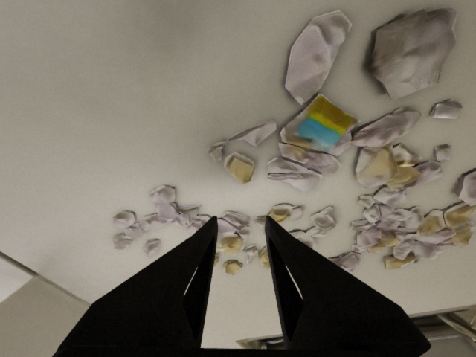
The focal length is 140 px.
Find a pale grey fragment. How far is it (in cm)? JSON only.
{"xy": [397, 252], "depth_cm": 18.6}
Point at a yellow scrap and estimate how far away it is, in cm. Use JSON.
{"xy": [236, 165], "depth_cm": 14.0}
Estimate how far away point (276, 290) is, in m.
0.082
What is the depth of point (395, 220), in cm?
16.6
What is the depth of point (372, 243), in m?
0.173
